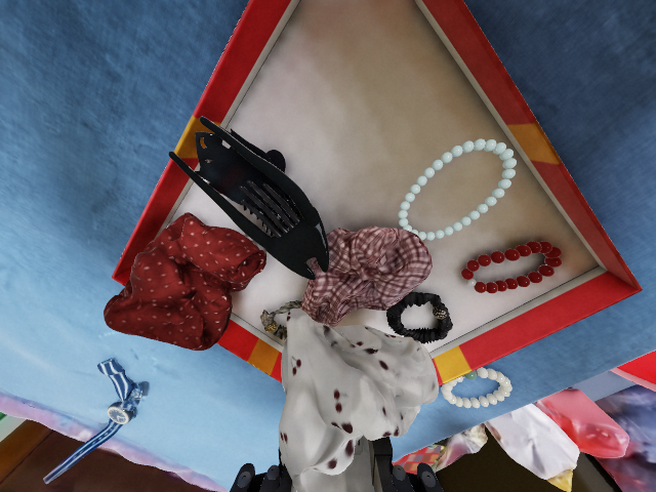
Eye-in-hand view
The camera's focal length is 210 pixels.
More than 0.07 meters between the camera and the red polka dot scrunchie at [160, 293]? Answer yes or no.
yes

What's the z-distance of the white spotted scrunchie at [367, 399] from the camera in meters? Roughly is fine.
It's roughly 0.07 meters from the lens.

In this picture, how far from the camera is the point at [34, 76] in meters? Roughly is fine.
Depth: 0.14 meters.

Is the white plastic bag at [555, 448] at less than 1 meter from the camera? Answer yes or no.
yes

